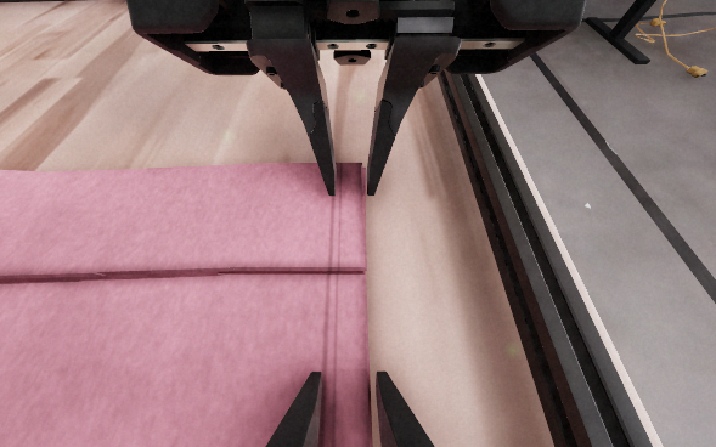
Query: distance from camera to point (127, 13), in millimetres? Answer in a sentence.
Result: The estimated depth of point (127, 13) from the camera is 297 mm.
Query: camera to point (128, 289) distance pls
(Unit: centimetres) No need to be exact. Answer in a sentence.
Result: Point (128, 289) has a depth from the camera of 11 cm.
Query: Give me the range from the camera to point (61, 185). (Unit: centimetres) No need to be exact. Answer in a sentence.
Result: In camera coordinates, point (61, 185) has a depth of 14 cm.
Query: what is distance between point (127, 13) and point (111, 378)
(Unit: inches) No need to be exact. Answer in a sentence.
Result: The distance from point (127, 13) to point (111, 378) is 19 in.
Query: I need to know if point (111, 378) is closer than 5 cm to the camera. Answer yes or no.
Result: no
